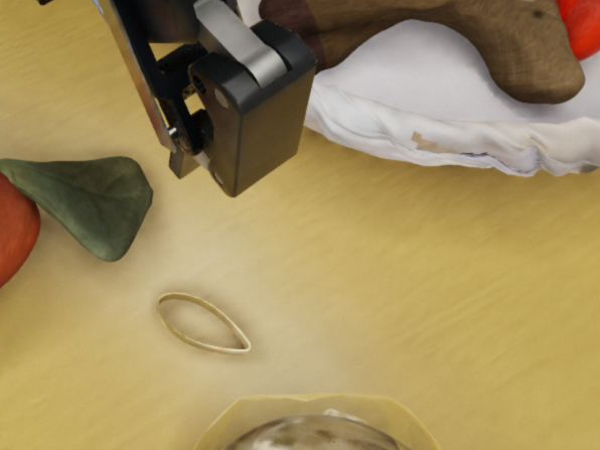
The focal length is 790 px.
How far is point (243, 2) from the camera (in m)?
0.485
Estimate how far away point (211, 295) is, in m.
0.417
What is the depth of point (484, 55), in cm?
47.7
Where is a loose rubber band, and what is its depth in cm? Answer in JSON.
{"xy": [237, 330], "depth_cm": 40.1}
